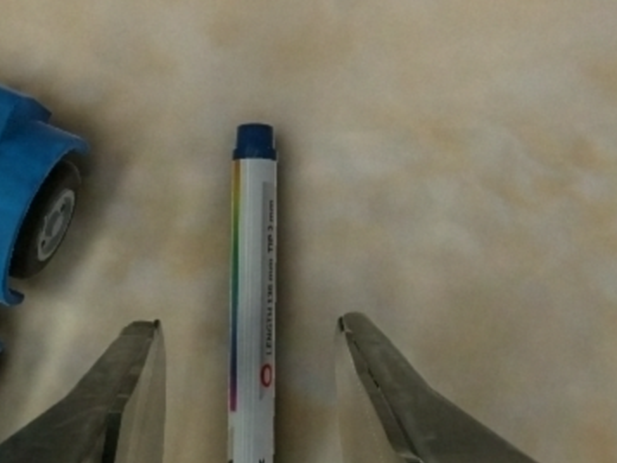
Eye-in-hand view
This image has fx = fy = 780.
Estimate depth: the surface at <282, 289>.
(A) 12.5cm
(B) 26.0cm
(C) 18.1cm
(D) 37.4cm
Answer:
(C) 18.1cm
What's the distance from my viewpoint to the white marker at <254, 374>?
(A) 5.7cm
(B) 9.8cm
(C) 16.8cm
(D) 3.3cm
Answer:
(C) 16.8cm
what depth is the surface at <56, 149> at
(A) 7.4cm
(B) 31.5cm
(C) 65.1cm
(D) 15.3cm
Answer:
(D) 15.3cm
